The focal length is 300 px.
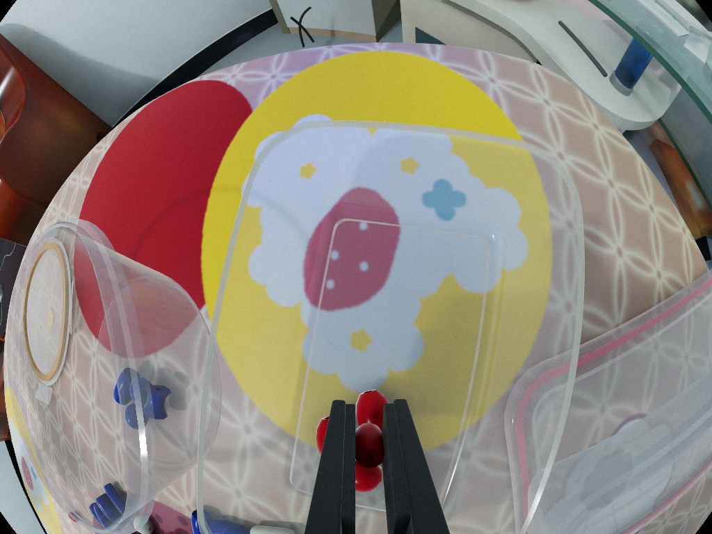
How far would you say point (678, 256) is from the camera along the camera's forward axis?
107 millimetres

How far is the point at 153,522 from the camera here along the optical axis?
0.407 ft

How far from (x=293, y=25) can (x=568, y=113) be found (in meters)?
1.196

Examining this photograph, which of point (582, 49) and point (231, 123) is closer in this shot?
point (231, 123)

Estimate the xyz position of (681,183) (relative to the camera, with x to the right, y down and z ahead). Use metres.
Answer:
(0.691, -0.177, 0.339)

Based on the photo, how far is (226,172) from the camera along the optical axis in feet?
0.536

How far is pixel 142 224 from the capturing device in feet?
0.555

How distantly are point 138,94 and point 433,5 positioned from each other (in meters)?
1.172

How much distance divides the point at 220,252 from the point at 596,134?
9.42 inches

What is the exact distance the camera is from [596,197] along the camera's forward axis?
4.92 inches

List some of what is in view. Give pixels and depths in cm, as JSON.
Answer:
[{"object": "clear round tub", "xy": [127, 311], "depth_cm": 7.7}]

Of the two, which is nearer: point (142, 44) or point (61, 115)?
point (61, 115)

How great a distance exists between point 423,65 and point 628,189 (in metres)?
0.152

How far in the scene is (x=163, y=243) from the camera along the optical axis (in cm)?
16.2

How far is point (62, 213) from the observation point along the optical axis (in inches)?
7.89

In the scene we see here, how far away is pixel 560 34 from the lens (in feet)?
0.900

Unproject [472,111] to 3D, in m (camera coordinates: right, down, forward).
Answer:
(0.067, -0.089, 0.146)

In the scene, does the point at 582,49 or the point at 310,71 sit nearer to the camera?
the point at 310,71
